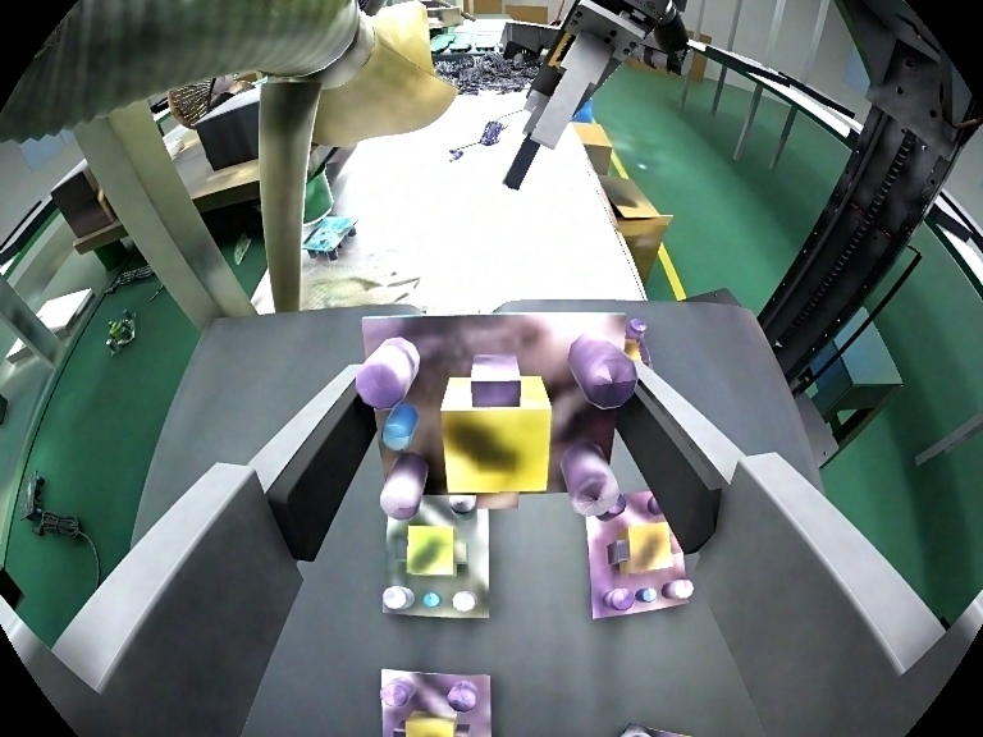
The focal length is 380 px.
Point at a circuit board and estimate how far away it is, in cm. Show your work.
Position in the image: (433, 406)
Edge pixels: (375, 418), (616, 413)
Size in the image = √((616 - 375)² + (418 - 413)²) = 241 px
Real size ≈ 5.2 cm
Depth = focal length · real size / size in the image = 380 · 5.2 / 241 = 8.2 cm
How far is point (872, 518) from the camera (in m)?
0.796
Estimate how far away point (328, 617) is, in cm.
12.5
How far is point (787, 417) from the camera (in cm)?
17.2
